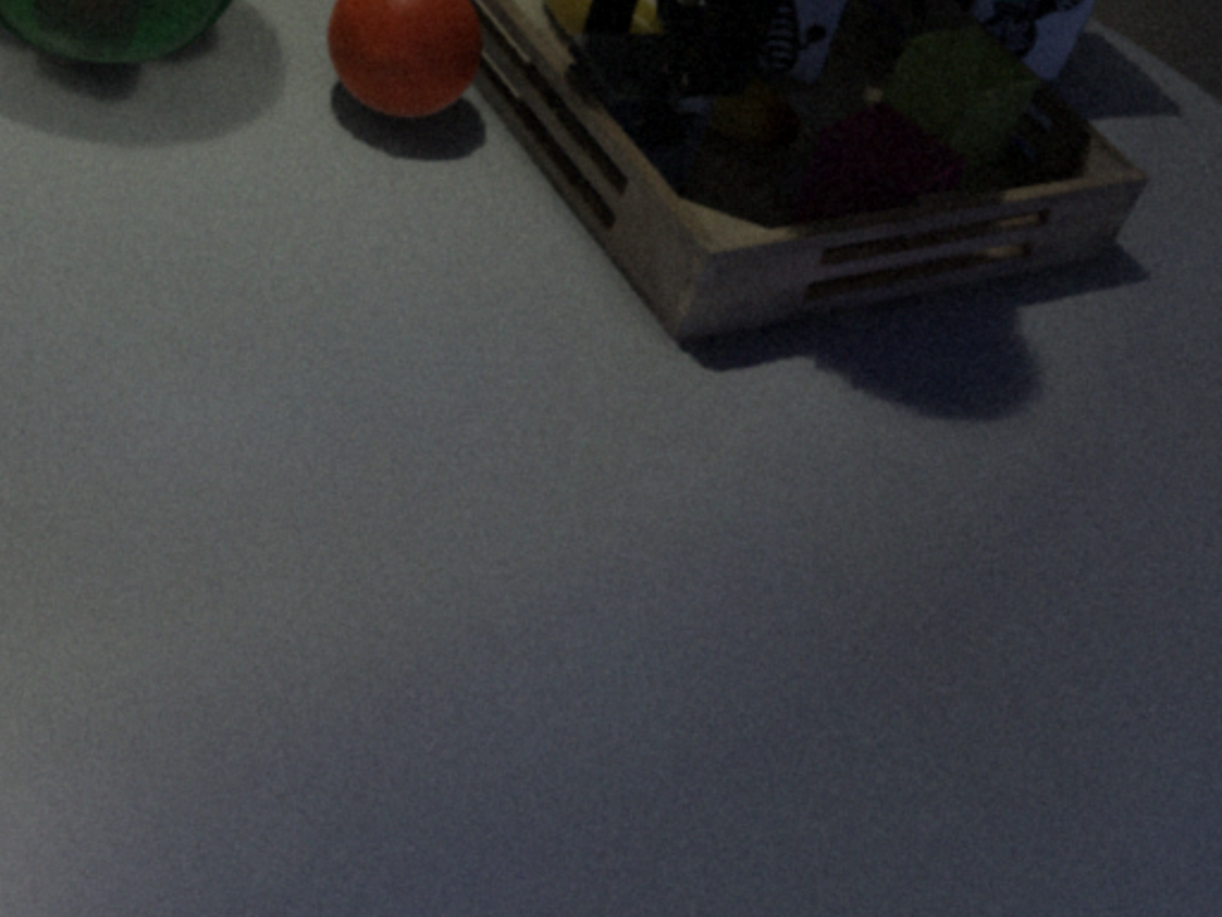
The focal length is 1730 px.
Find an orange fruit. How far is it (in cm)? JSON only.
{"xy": [426, 29], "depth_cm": 77.2}
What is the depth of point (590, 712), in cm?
59.6
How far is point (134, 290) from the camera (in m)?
0.69
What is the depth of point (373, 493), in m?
0.64
